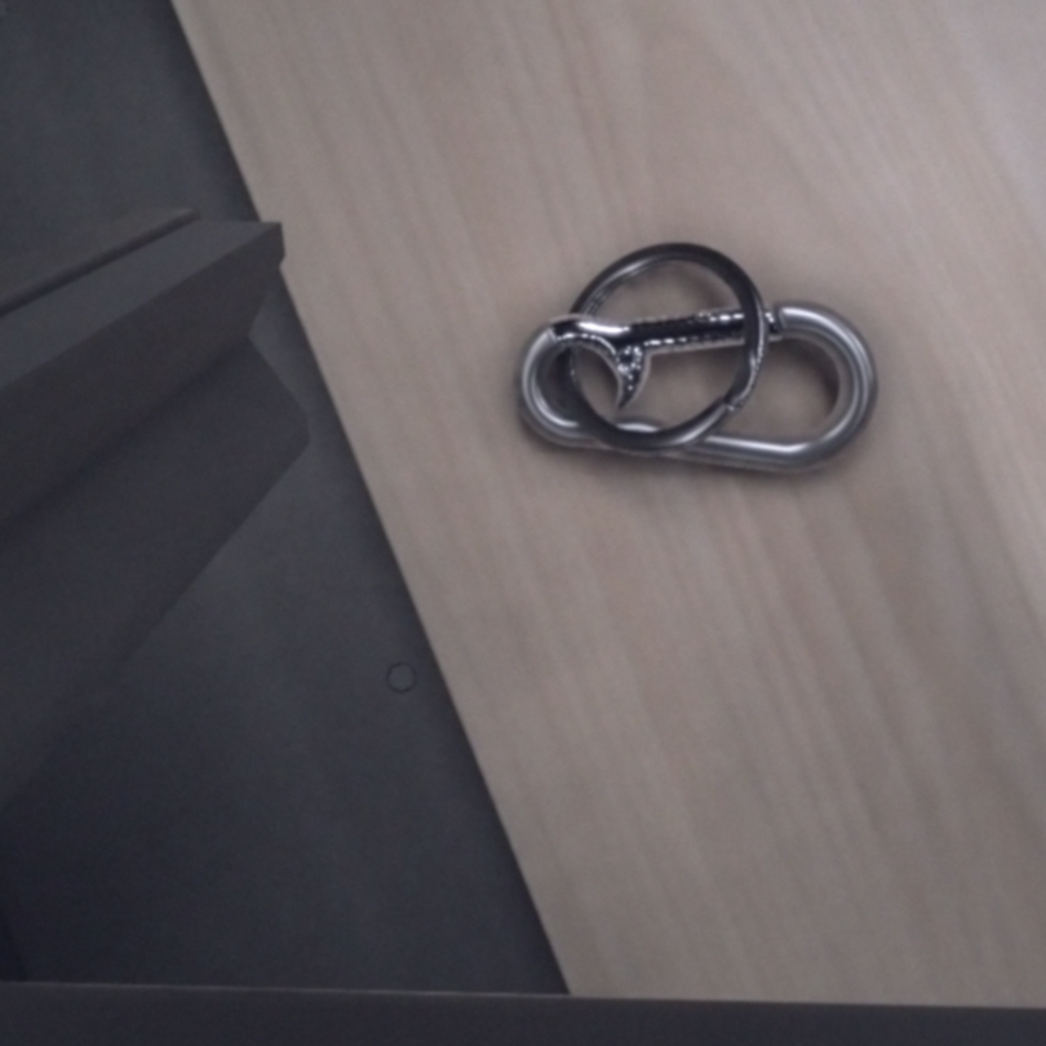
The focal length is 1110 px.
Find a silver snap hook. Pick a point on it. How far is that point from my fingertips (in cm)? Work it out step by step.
Where the fingertips would meet: pixel (712, 304), depth ≈ 11.1 cm
Silver snap hook: pixel (820, 443), depth ≈ 14.8 cm
Ahead = object depth - fingertip depth = 14.8 - 11.1 = 3.7 cm
Right of the fingertips ≈ 1.5 cm
Down from the fingertips ≈ 1.5 cm
Straight-line distance = √(ahead² + right² + down²) = √(3.7² + 1.5² + 1.5²) = 4.3 cm
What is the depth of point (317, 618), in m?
0.372
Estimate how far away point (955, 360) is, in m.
0.154
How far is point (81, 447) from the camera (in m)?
0.072
